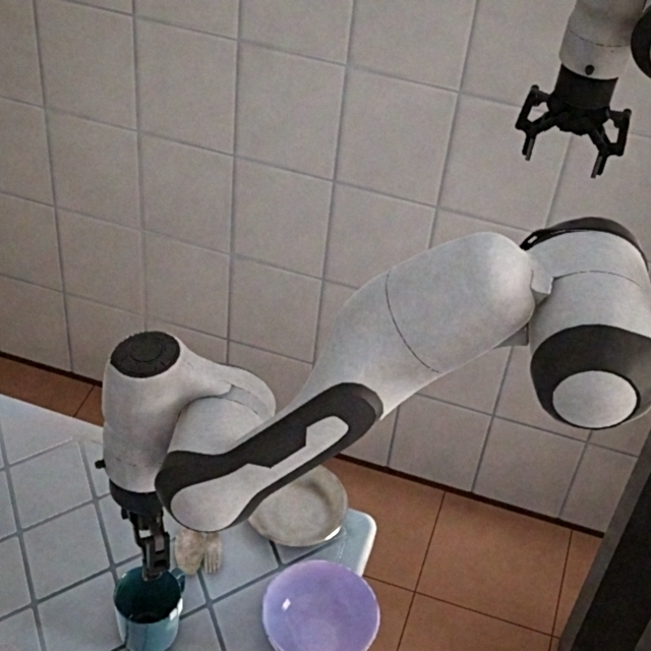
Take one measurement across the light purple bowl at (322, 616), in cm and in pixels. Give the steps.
Real size: about 14.8 cm
Edge pixels: (261, 605), (378, 605)
Size in the image = 378 - 261 = 117 px
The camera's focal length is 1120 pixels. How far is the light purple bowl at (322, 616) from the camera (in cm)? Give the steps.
Distance from the camera = focal length * real size / size in the image = 1120 * 14.8 / 117 = 141.7 cm
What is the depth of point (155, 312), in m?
2.55
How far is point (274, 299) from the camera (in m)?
2.40
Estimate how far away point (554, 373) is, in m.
0.92
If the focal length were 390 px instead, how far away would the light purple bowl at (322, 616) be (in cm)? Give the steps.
Distance from the camera = focal length * real size / size in the image = 390 * 14.8 / 117 = 49.3 cm
